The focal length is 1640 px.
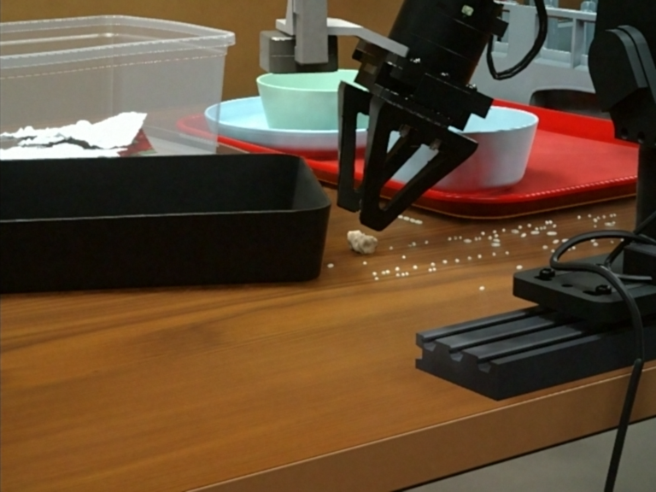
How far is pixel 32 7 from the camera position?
146.0 cm

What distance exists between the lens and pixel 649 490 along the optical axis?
2.616 meters

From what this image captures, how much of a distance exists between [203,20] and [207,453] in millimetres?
929

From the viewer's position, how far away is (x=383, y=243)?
103.9 cm

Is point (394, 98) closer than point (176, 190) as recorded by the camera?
Yes

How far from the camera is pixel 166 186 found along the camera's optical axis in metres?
1.096

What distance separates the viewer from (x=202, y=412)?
73.7cm

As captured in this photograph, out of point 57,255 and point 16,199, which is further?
point 16,199

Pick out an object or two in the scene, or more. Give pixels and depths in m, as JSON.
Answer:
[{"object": "food crumb", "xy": [354, 242], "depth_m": 1.014}, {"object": "black bin", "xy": [143, 244], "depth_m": 0.921}]

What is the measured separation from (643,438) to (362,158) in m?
1.683

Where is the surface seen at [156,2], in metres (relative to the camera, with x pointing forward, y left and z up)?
(1.532, 0.160, 0.227)

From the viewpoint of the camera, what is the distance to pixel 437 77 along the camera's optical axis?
37.62 inches

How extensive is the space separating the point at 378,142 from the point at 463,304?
0.389ft

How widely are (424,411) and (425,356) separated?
0.182ft

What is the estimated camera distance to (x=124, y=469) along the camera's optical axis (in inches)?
26.45

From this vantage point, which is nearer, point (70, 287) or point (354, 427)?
point (354, 427)

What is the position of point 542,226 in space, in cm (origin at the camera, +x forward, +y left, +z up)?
(108.4, -14.2, 1.3)

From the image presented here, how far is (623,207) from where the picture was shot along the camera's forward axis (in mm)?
1140
